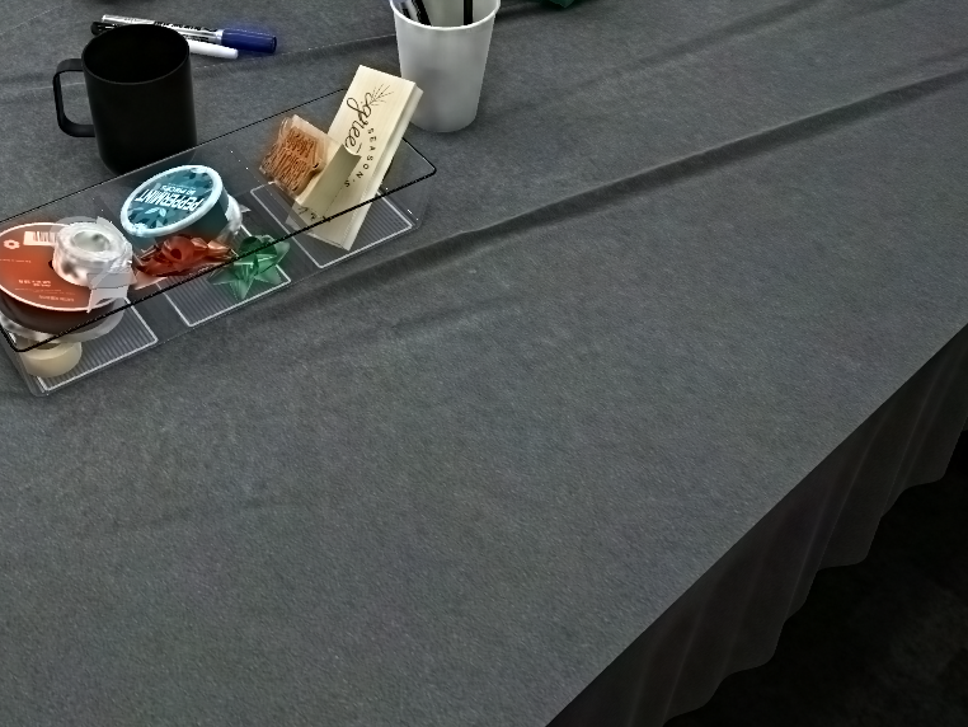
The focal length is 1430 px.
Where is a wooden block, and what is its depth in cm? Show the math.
Location: (306, 155)
Opposite edges: (287, 193), (325, 133)
Size in the image = √((325 − 287)² + (193 − 133)²) = 71 px
Physical size ≈ 5.1 cm
Distance from the camera = focal length × physical size / size in the image = 1430 × 5.1 / 71 = 102.7 cm
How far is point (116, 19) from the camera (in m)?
1.29
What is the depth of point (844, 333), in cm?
101.1
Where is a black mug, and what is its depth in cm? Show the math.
Location: (136, 108)
Opposite edges: (56, 108), (193, 90)
Size in the image = √((193 − 56)² + (108 − 90)²) = 138 px
Physical size ≈ 11.3 cm
Distance from the camera = focal length × physical size / size in the image = 1430 × 11.3 / 138 = 117.1 cm
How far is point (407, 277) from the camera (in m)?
1.05
